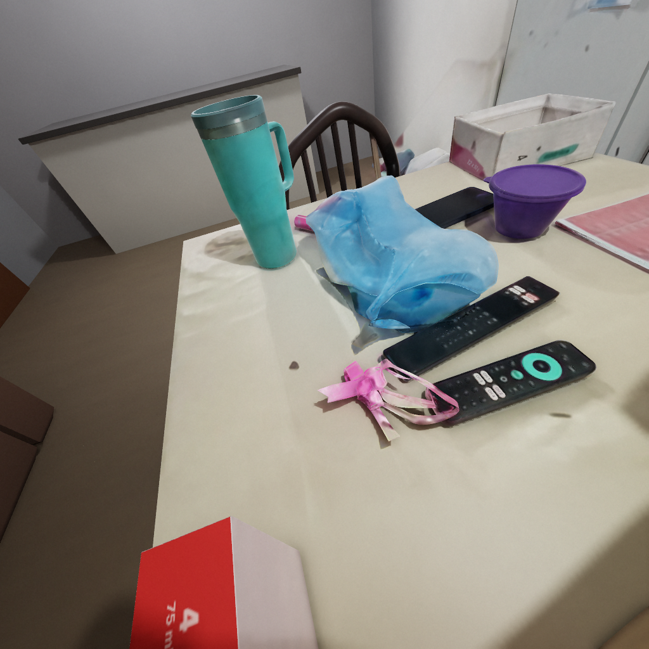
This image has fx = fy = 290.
In this picture, how far from the camera is the black remote at pixel [500, 306], in m? -> 0.35 m.
How far apart are the white open box at pixel [534, 139] and the blue plastic bag at pixel [354, 225] in real space, point to point, in m? -> 0.43 m.
How far away from the viewer does the spot at pixel [111, 425] sit, in m? -> 1.29 m.
